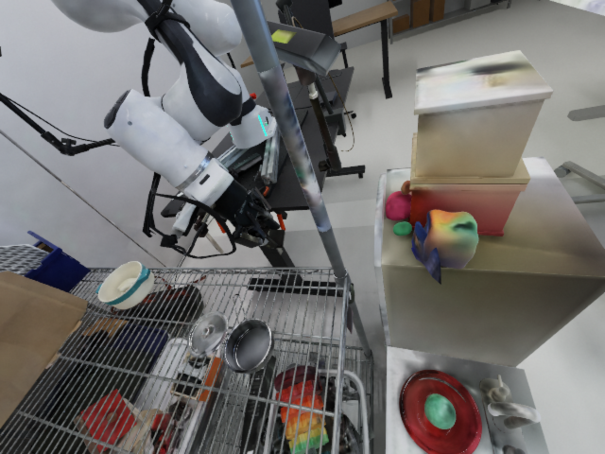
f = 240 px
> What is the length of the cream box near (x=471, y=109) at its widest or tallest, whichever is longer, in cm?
16.2
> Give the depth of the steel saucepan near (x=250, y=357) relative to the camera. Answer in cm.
47.0
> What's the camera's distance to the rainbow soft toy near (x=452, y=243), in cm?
30.4
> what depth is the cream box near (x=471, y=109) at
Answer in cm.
25.7
